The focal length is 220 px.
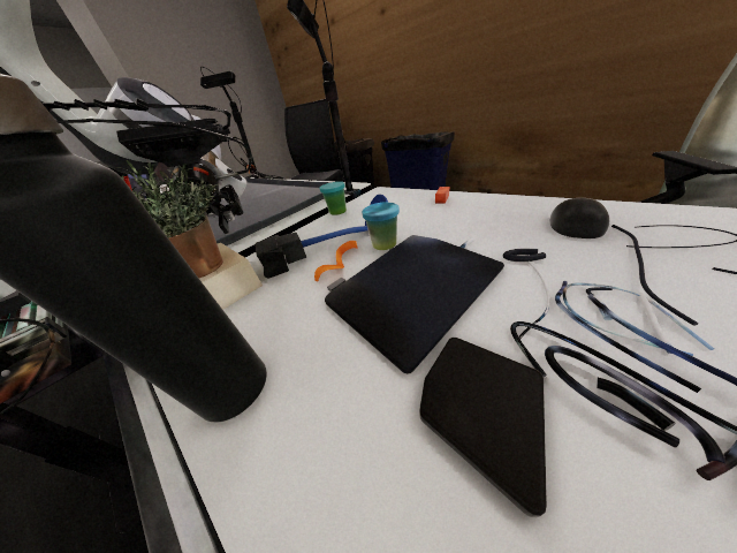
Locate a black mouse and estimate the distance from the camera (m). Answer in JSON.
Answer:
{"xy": [568, 216], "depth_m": 0.394}

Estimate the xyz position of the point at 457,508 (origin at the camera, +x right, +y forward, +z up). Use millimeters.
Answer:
(63, 156, -163)

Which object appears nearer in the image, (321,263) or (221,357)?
(221,357)

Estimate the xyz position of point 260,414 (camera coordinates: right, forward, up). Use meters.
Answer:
(-0.111, 0.228, -0.141)

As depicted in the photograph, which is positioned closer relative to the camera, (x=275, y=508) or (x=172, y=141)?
(x=275, y=508)

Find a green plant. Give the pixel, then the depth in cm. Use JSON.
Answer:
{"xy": [196, 232], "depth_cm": 31.7}

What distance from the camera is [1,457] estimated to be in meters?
0.979

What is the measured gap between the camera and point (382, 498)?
0.543 ft

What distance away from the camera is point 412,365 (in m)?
0.236

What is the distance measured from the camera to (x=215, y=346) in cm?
18.9

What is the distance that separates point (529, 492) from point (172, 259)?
0.956ft

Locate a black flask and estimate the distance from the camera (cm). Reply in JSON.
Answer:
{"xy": [57, 233], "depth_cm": 11.0}

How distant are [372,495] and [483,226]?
0.474 metres

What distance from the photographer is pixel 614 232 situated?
1.270 ft

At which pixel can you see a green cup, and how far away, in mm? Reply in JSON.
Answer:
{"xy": [336, 205], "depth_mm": 633}

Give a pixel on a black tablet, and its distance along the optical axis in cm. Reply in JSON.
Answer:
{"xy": [425, 307], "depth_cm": 29.9}

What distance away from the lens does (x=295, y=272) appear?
435 millimetres

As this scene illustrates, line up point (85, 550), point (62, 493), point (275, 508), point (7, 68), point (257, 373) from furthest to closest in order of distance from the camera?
point (62, 493) > point (85, 550) > point (7, 68) > point (257, 373) > point (275, 508)

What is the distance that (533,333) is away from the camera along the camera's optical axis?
255 mm

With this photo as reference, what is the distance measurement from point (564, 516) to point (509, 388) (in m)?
0.078

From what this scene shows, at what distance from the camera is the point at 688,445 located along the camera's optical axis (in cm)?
16.4

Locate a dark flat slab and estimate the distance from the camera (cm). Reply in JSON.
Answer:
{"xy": [455, 404], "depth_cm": 19.4}

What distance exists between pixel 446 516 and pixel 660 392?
8.01 inches
